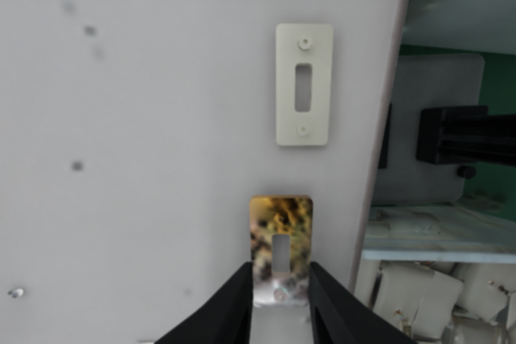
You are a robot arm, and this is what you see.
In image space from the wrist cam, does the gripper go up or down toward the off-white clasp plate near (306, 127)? up
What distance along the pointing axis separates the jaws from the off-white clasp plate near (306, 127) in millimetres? 19
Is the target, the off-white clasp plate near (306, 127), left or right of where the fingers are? right
